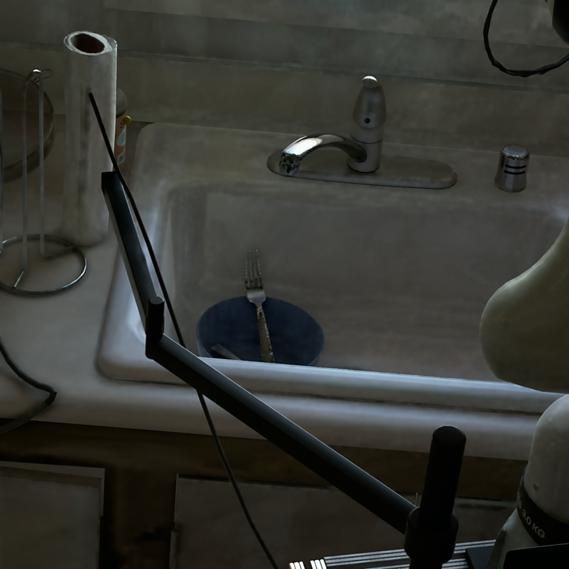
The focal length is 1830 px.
From the viewpoint of this photo, the faucet spout at (303,148) is 224 cm away.
The span of the chrome air gap cap at (511,174) along its longest direction is 7 cm.
The physical width of the chrome air gap cap at (511,174) comes out to 4 cm.
